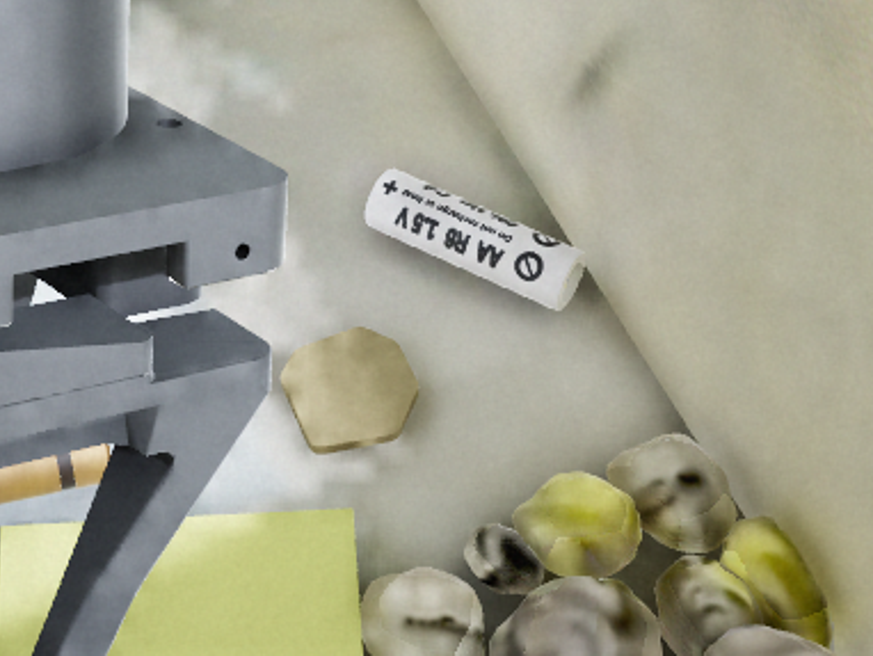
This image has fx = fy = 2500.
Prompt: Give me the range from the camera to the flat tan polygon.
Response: 531 mm

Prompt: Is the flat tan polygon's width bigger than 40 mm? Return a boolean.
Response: false

